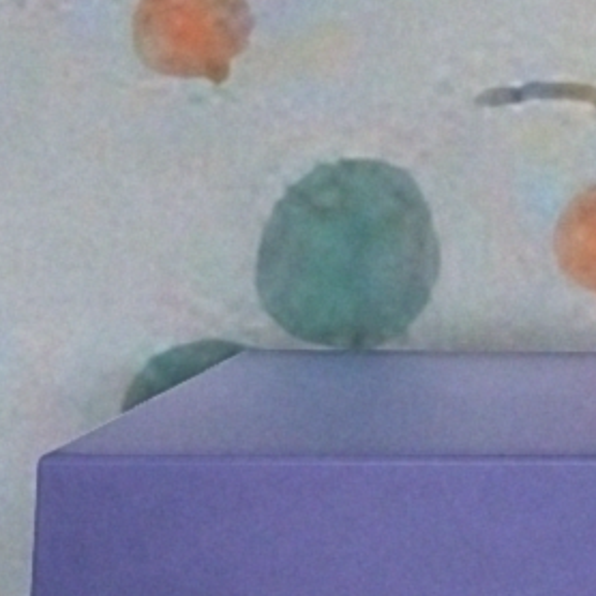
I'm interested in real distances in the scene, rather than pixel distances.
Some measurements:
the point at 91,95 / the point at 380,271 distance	0.064 metres
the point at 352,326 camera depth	0.138 metres
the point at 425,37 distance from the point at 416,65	0.006 metres
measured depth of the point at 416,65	0.133 metres
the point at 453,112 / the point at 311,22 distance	0.032 metres
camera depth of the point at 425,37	0.132 metres
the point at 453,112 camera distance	0.132 metres
